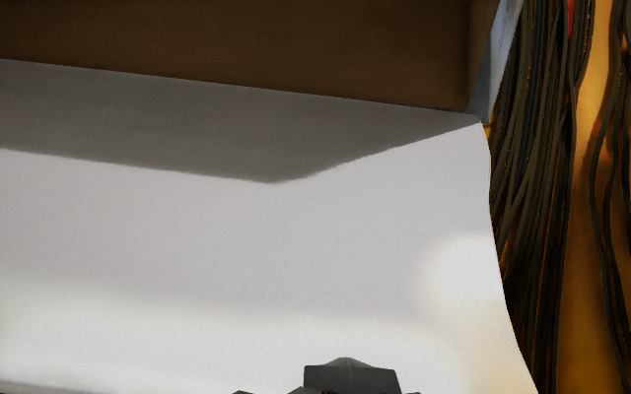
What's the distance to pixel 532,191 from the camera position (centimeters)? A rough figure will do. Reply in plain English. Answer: About 39 cm.
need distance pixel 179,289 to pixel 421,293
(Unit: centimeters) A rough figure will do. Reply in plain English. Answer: Just about 9 cm.
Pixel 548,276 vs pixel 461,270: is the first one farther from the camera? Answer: Yes.
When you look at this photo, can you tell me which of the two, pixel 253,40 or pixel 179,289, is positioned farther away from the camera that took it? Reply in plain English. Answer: That would be pixel 253,40.
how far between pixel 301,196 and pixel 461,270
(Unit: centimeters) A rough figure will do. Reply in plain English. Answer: That's roughly 8 cm.
